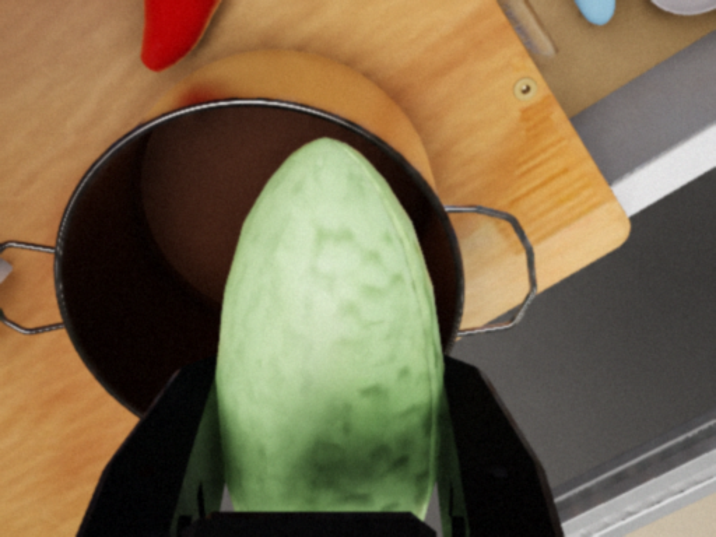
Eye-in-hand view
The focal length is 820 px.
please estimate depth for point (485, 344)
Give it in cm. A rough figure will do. 116 cm
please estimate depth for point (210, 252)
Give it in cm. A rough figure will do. 26 cm
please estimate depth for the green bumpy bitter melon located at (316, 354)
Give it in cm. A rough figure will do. 13 cm
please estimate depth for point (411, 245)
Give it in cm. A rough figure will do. 14 cm
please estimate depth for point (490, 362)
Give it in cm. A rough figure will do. 118 cm
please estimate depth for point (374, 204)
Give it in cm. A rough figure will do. 14 cm
